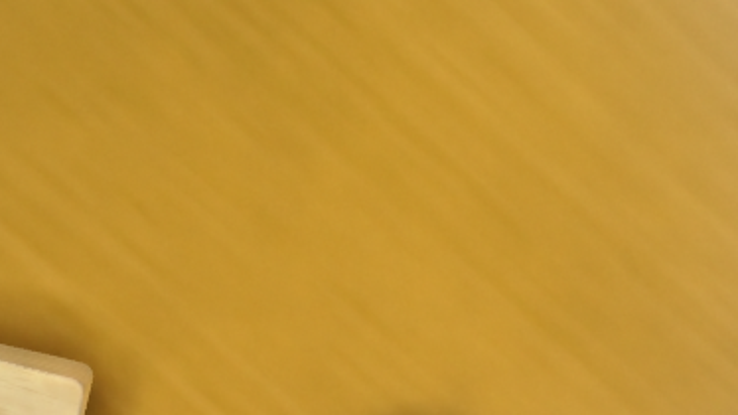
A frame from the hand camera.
1. What's the distance to the spot at pixel (383, 8) from the camera position? Measure in cm. Leave out the unit.
19.4
2. I'd like the distance from the camera to the spot at pixel (693, 52). Measure in cm. Leave out the unit.
19.9
3. How distant is the spot at pixel (366, 188) from the spot at pixel (693, 52)? Measure in cm. Leave out the unit.
6.3
